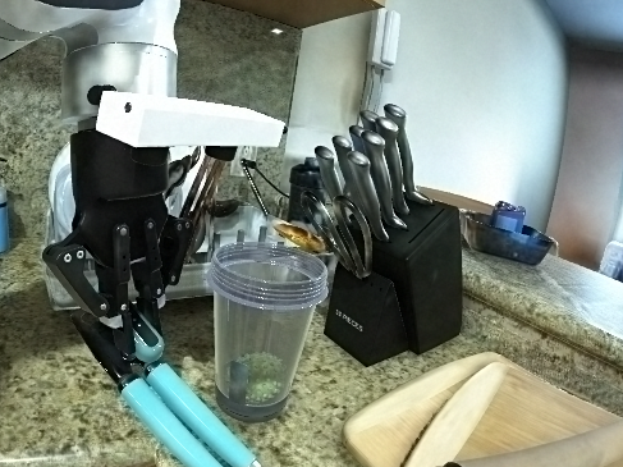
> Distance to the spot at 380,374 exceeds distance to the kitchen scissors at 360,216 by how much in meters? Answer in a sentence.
Depth-wise, the spot at 380,374 exceeds the kitchen scissors at 360,216 by 0.074m.
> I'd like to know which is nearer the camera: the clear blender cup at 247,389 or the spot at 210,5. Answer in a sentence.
Comparing the clear blender cup at 247,389 with the spot at 210,5, the nearer to the camera is the clear blender cup at 247,389.
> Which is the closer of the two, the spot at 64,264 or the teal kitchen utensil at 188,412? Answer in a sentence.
From the camera's viewpoint, the closer of the spot at 64,264 and the teal kitchen utensil at 188,412 is the spot at 64,264.
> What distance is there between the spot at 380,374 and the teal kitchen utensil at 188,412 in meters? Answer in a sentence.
The real-world distance between the spot at 380,374 and the teal kitchen utensil at 188,412 is approximately 0.256m.
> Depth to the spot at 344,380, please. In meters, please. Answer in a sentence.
The distance between the lens and the spot at 344,380 is 0.391m.
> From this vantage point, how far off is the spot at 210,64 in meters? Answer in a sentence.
The spot at 210,64 has a depth from the camera of 0.743m.
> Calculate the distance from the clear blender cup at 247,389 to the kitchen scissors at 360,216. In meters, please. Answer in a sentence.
The vector from the clear blender cup at 247,389 to the kitchen scissors at 360,216 has a length of 0.193m.
